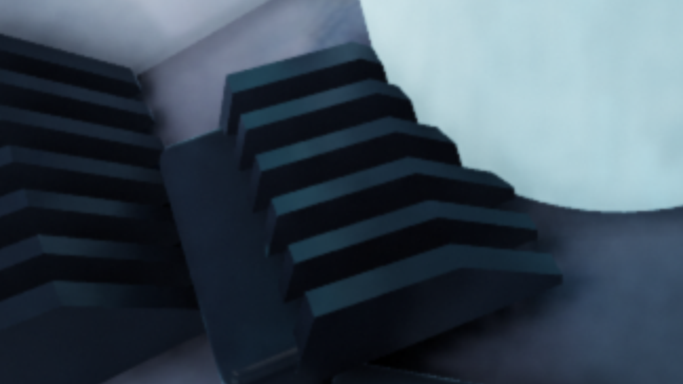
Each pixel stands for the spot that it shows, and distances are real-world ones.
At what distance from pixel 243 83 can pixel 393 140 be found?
20 millimetres

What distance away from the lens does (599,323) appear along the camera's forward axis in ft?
0.348

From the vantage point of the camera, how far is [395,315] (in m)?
0.096

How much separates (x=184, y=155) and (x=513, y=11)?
50mm

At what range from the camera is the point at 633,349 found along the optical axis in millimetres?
104

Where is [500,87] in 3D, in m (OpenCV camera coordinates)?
(0.017, -0.011, 0.093)

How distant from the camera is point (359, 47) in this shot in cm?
11.5

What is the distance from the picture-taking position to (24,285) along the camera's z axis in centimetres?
10.4

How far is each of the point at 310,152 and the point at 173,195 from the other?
1.9cm

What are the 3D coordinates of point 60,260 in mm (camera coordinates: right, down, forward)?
(-30, 8, 103)

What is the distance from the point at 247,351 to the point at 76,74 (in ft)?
0.165

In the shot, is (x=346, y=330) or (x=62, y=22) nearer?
(x=346, y=330)

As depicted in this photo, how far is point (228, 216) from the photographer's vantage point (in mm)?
109

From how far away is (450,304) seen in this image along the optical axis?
0.324ft

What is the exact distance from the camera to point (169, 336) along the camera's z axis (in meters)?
0.112
